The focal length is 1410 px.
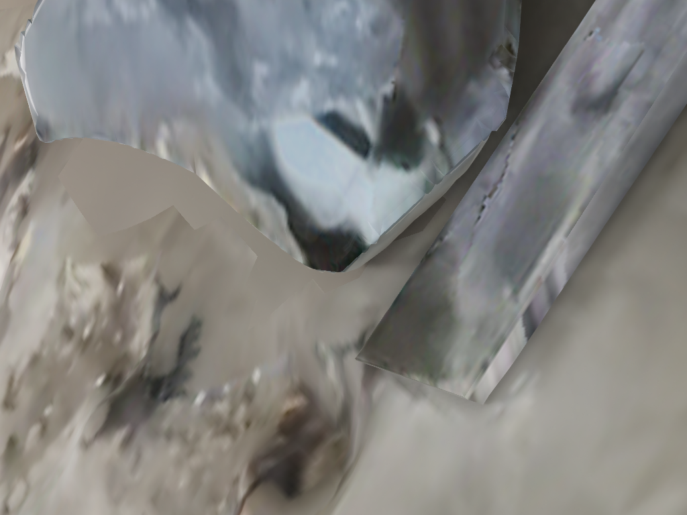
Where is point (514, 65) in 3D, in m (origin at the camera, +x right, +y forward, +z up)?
(0.070, 0.579, 0.079)

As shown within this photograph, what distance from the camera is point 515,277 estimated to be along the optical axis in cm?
58.0

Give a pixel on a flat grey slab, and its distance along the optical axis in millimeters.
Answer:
[620,82], 571 millimeters

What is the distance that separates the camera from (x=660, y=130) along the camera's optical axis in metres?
0.568

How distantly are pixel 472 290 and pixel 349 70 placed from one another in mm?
106

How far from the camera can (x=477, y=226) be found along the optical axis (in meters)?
0.603

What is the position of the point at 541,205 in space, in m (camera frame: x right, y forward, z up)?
(0.081, 0.581, 0.021)

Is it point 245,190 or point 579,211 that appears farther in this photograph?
point 245,190

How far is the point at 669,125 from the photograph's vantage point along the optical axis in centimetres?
56.9

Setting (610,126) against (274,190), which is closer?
(610,126)

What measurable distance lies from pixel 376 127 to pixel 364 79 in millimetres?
21

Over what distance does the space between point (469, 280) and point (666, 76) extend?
0.117 m

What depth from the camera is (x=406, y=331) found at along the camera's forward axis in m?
0.615

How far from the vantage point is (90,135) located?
23.65 inches

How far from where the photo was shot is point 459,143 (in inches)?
23.04

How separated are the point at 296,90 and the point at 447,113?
0.065 metres

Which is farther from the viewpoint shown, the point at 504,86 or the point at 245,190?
the point at 245,190

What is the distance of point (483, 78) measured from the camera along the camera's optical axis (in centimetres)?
58.1
